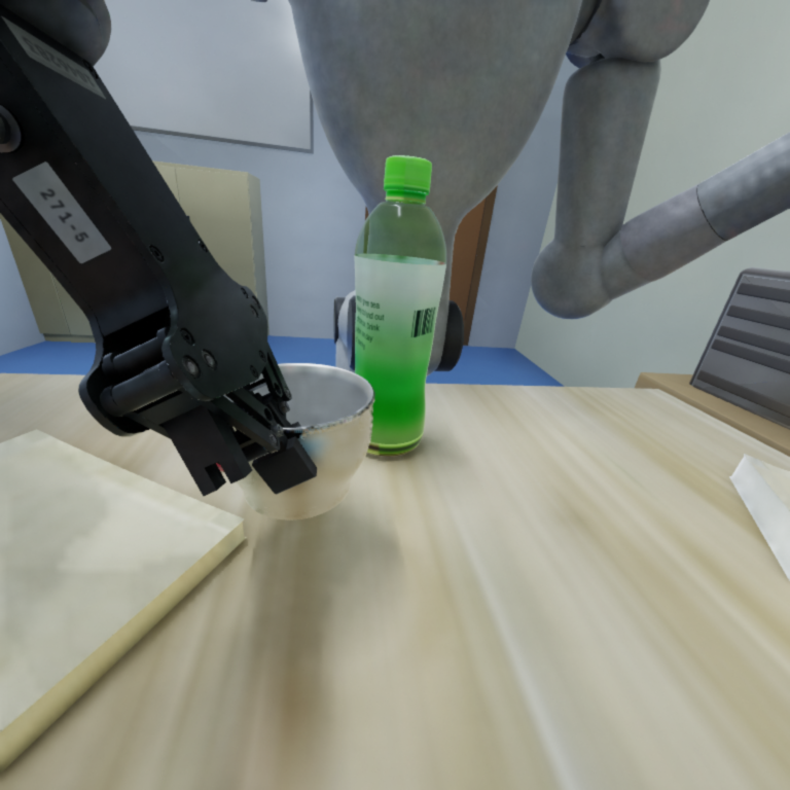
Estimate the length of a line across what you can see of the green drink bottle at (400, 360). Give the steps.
True span ≈ 18.9 cm
Endpoints: (400, 190), (400, 455)
Span in pixels = 455 − 190 = 265 px
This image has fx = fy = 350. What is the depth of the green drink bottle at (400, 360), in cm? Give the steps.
Depth = focal length × true span / span in pixels = 350 × 18.9 / 265 = 25.0 cm
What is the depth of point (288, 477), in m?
0.141
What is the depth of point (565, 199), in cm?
47.6
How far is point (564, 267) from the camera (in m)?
0.513
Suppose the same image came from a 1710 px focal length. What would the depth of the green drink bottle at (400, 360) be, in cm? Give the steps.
Depth = focal length × true span / span in pixels = 1710 × 18.9 / 265 = 122.0 cm
